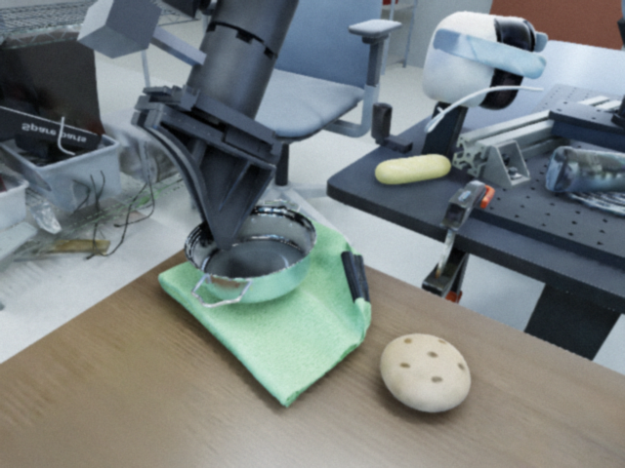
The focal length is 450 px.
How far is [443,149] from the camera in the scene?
0.58m

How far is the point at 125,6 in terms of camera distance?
25.2cm

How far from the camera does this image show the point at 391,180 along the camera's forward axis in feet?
1.68

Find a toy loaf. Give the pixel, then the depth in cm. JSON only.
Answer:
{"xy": [430, 169], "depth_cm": 52.5}

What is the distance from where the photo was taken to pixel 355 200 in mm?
498

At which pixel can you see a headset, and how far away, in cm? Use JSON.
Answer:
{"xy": [465, 38], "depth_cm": 48.1}

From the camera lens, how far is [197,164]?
1.054ft

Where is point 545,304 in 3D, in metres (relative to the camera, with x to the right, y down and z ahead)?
(0.263, 0.080, 0.502)

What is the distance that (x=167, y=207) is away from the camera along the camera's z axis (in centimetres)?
178.9

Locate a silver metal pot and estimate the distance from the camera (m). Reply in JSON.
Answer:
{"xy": [269, 245], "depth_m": 0.382}

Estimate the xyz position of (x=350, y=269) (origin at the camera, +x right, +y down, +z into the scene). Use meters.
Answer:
(0.028, 0.027, 0.337)

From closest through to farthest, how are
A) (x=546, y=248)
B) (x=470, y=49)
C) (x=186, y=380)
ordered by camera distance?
(x=186, y=380) < (x=546, y=248) < (x=470, y=49)

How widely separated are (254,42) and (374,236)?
142.8 centimetres

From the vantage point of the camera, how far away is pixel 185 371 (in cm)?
29.3

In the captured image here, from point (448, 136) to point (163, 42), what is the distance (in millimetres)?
384

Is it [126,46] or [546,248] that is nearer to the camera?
[126,46]

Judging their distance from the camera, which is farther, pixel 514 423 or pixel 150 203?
pixel 150 203

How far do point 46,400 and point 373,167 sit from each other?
0.41m

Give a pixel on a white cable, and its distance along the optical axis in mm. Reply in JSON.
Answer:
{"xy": [427, 129], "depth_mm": 441}

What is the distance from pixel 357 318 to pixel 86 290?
4.207 feet

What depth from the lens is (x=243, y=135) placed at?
331mm
